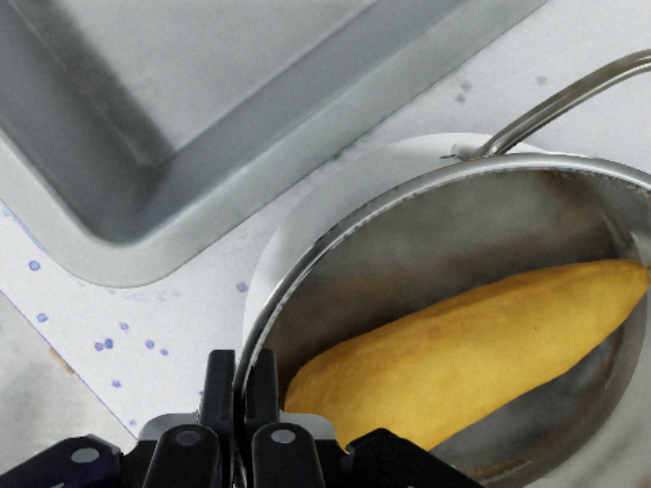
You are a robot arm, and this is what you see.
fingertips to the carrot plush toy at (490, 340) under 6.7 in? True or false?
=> true
